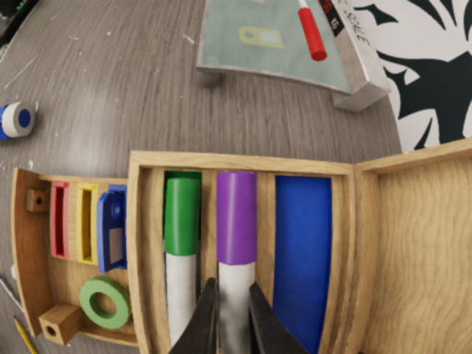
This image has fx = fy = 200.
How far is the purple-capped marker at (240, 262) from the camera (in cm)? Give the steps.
Actual size ≈ 1.5 cm
Endpoints: (218, 262), (254, 262)
Size in pixels = 254 − 218 = 36 px
Depth = focal length × actual size ÷ size in pixels = 200 × 1.5 ÷ 36 = 8.3 cm
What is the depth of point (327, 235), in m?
0.131
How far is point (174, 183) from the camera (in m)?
0.100
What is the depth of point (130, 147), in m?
0.176
